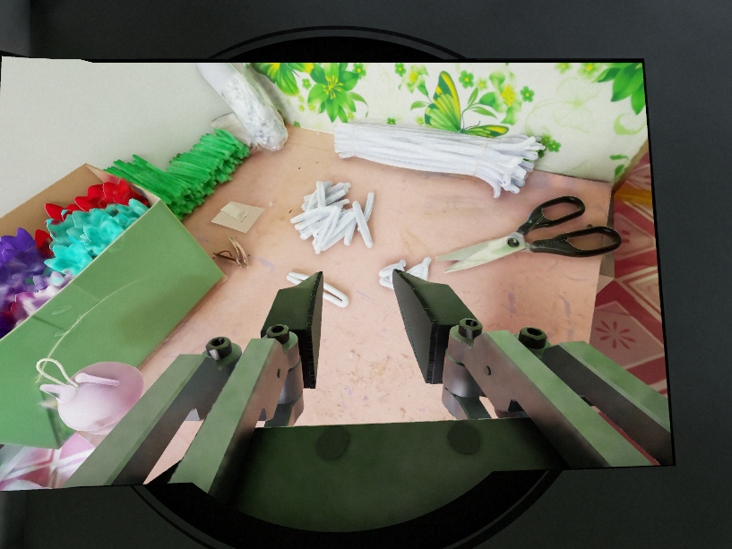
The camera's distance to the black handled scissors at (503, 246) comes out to 15.4 inches.
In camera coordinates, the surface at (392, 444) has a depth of 1.8 inches.
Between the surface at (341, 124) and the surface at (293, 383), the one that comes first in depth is the surface at (293, 383).
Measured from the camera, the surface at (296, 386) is 2.9 inches away.
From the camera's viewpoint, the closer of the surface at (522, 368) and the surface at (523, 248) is the surface at (522, 368).
